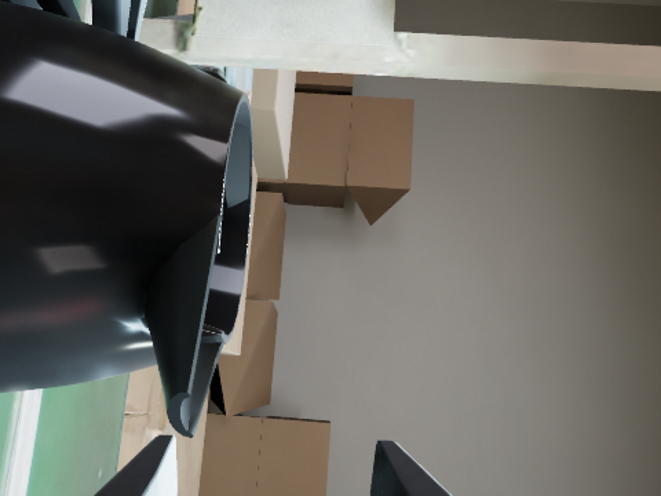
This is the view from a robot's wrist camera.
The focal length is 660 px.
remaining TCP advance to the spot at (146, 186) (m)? 0.062 m
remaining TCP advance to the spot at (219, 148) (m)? 0.074 m
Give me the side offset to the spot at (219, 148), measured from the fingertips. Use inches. left 0.5 in
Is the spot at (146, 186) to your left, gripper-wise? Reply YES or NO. YES
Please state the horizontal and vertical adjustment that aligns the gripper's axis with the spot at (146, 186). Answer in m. left 0.031 m and up 0.030 m
